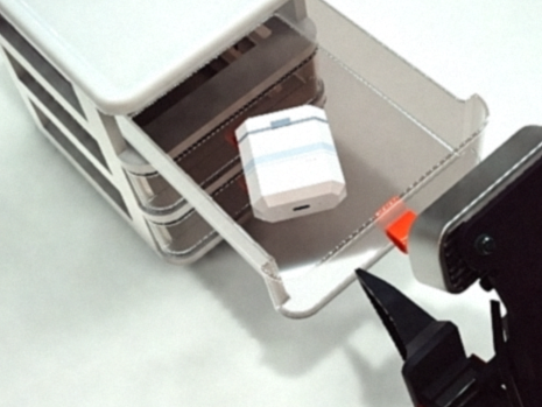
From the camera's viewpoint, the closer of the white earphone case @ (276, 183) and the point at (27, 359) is the white earphone case @ (276, 183).
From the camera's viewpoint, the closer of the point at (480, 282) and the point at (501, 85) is the point at (480, 282).
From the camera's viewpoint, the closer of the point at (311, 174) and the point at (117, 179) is the point at (311, 174).
